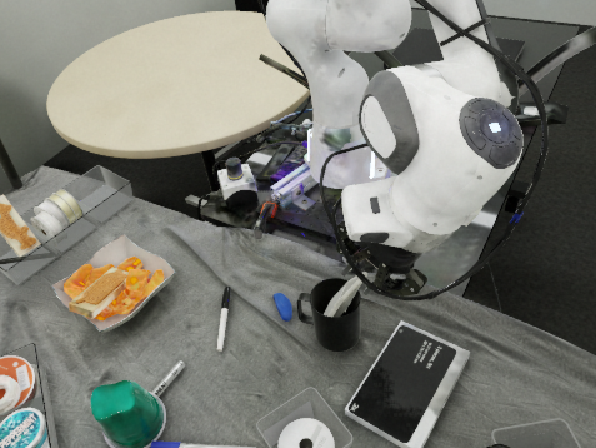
The green cup near x=138, y=416 lies at a distance from the white snack tray near x=121, y=253 of about 41.6 cm.
From the viewpoint of this photo, the black cup near x=346, y=324 is 87.2 cm away.
Looking at the spot at x=441, y=202 and the flat box near x=409, y=381, the one further back is the flat box near x=409, y=381.
The black cup near x=346, y=324 and the flat box near x=409, y=381 sit about 12.9 cm from each other.
The distance from the camera to the white snack tray near x=121, y=253 is 110.5 cm.
The green cup near x=138, y=416 sits 77.6 cm from the camera.
